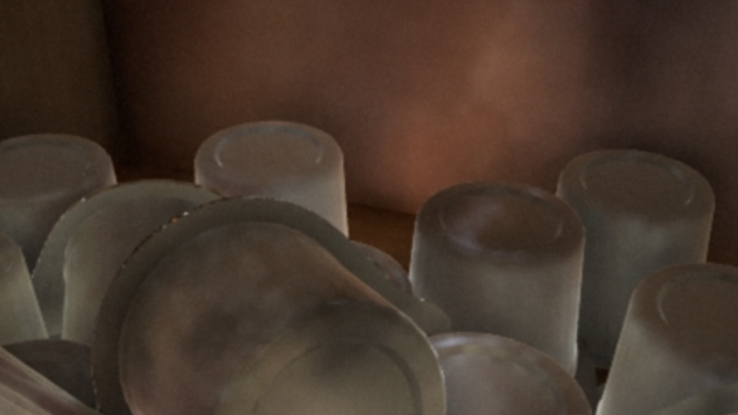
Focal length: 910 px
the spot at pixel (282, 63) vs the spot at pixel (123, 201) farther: the spot at pixel (282, 63)
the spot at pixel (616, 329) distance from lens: 6 inches
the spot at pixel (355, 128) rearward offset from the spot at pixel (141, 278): 3 inches
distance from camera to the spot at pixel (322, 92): 7 inches
